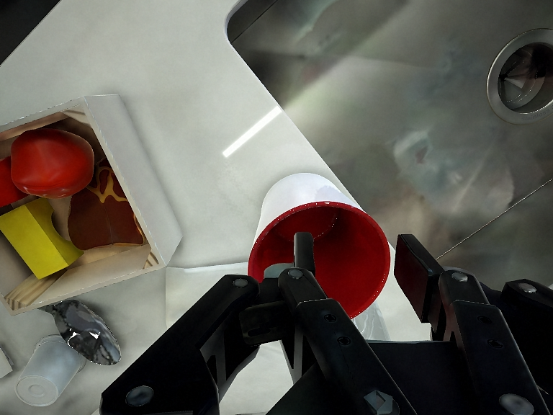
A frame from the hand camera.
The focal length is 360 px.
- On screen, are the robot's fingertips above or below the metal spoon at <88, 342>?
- The robot's fingertips appear above the metal spoon at <88, 342> in the camera image.
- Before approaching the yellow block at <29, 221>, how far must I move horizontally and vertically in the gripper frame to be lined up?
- Go 23.5 cm to the left and 3.0 cm down.
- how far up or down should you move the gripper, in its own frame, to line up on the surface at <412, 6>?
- The up/down offset of the surface at <412, 6> from the tool axis, in gripper coordinates, is 16.2 cm up.
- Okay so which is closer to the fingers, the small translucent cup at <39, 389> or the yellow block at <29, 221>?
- The nearer one: the yellow block.
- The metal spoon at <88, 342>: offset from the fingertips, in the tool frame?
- In the end effector's own frame, reaching the metal spoon at <88, 342> takes a move of 22.5 cm to the left, 16.8 cm down and 13.4 cm forward.
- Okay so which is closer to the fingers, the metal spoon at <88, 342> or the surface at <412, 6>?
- The nearer one: the metal spoon at <88, 342>.
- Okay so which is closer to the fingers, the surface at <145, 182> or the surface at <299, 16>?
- The nearer one: the surface at <145, 182>.
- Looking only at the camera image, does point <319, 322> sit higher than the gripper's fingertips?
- No.
